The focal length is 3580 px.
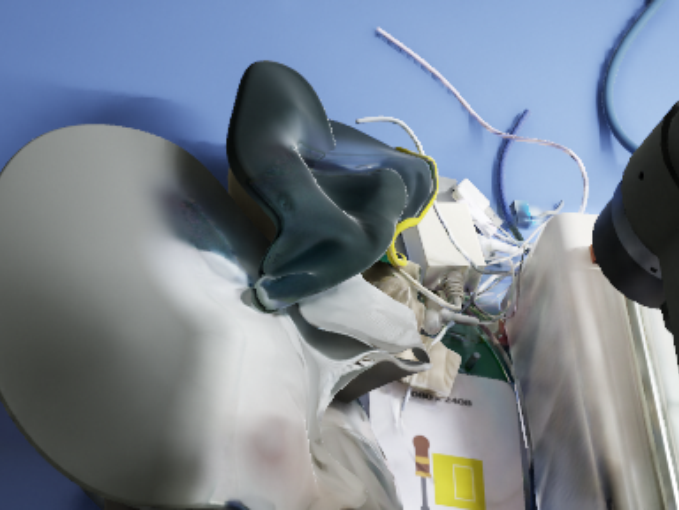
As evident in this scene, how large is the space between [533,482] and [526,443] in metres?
0.029

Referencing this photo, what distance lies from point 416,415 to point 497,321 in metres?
0.085

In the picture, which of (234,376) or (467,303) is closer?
(234,376)

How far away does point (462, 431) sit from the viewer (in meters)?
1.984

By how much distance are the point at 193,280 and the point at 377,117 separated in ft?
0.650

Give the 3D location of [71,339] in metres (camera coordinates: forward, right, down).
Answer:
(1.823, -0.136, 0.043)

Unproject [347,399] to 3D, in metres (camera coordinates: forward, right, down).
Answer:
(1.936, 0.004, 0.078)

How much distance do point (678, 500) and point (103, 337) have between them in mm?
318

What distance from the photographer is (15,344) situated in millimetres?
1824

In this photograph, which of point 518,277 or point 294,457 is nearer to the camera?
point 294,457

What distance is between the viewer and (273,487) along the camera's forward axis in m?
1.803

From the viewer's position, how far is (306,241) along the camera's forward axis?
1.915m

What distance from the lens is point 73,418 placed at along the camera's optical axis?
1.800 m

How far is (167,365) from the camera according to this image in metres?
1.820

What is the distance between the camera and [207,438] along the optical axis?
1801 millimetres

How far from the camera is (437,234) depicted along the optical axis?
2.034 metres

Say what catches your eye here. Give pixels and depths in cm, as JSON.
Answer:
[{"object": "work glove", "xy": [370, 151], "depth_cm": 201.5}, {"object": "white rectangular block", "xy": [458, 197], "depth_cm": 207.1}]
